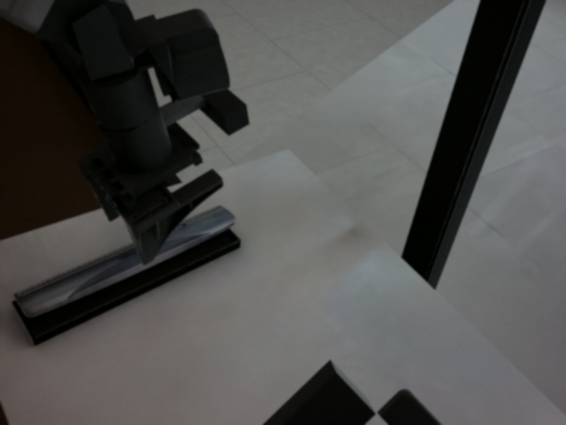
the surface at (271,246) distance from viewpoint - 757 millimetres
the surface at (36,189) distance from viewpoint - 1912 millimetres
the surface at (521,40) distance from viewpoint - 665 millimetres
the surface at (21,83) distance from viewpoint - 2334 millimetres
the surface at (53,326) distance from viewpoint - 628 millimetres
the surface at (202,24) distance from viewpoint - 512 millimetres
